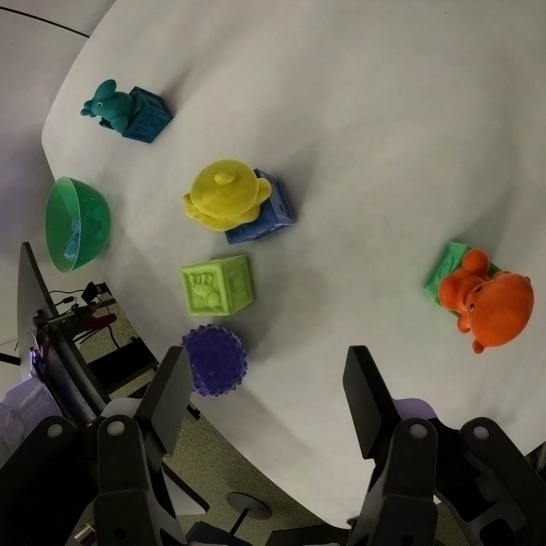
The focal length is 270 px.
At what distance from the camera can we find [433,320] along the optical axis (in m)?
0.238

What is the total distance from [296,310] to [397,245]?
0.420 feet

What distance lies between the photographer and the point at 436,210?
0.221 m

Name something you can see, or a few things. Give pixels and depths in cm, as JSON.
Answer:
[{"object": "light green block", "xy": [224, 288], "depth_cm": 25.5}, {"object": "yellow toy", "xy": [227, 195], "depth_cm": 15.8}, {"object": "purple ball", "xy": [227, 352], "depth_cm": 26.8}, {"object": "green bowl", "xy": [72, 201], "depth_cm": 37.1}, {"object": "orange toy", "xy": [512, 298], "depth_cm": 10.6}, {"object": "coat stand", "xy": [221, 536], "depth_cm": 100.4}]

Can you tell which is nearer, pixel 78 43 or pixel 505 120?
pixel 505 120

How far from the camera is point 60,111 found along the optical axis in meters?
0.429

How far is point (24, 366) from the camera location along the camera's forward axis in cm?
55.8

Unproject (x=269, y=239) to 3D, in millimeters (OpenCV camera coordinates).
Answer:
(-3, -37, 288)

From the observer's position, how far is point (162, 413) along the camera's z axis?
0.220 ft

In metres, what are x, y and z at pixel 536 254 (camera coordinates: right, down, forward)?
(0.274, -0.019, 0.182)

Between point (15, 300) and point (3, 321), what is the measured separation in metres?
0.169

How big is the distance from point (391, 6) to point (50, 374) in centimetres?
81.7

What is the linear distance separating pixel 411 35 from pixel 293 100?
16.5 cm

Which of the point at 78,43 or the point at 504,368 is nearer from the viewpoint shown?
the point at 504,368

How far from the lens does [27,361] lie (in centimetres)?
52.0

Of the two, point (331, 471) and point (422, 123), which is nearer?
point (422, 123)

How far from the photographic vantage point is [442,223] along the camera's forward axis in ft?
0.723

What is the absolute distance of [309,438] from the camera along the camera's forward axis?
31.6 cm
